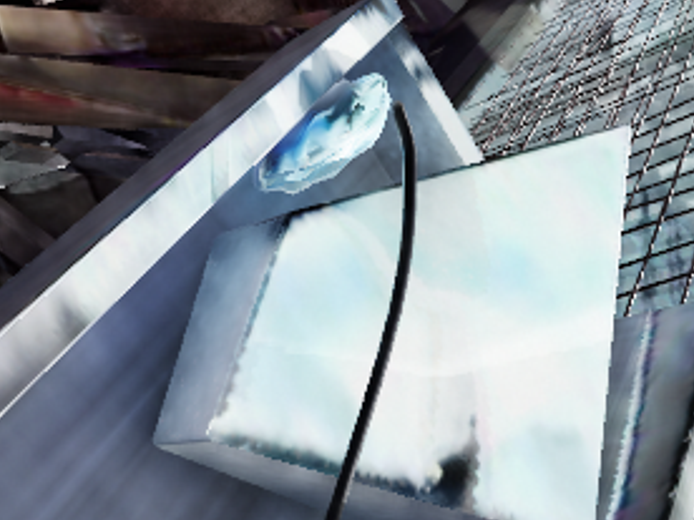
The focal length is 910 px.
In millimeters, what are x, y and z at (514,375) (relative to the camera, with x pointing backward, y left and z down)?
(-277, -52, 36)

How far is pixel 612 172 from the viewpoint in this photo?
0.329m

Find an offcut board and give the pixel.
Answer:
[38, 91]

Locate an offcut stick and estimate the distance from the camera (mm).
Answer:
(13, 227), 717 mm

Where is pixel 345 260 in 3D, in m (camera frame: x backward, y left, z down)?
(-0.266, 0.000, 0.000)

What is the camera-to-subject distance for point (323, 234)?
0.873 feet

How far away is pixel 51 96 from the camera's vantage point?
0.786 metres

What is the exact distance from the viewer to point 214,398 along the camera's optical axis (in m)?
0.246

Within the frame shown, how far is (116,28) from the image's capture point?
2.834 feet

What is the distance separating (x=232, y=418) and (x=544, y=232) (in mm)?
125

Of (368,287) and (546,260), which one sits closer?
(368,287)

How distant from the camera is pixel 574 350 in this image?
291mm

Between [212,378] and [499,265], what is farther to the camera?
[499,265]

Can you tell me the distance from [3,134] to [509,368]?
59.6 centimetres

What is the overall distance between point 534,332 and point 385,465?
6.9 centimetres

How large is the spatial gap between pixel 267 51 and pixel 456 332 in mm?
765

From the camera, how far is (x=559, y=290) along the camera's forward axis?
0.297 meters

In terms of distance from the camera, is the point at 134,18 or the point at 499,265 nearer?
the point at 499,265

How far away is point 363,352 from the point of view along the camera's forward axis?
260mm
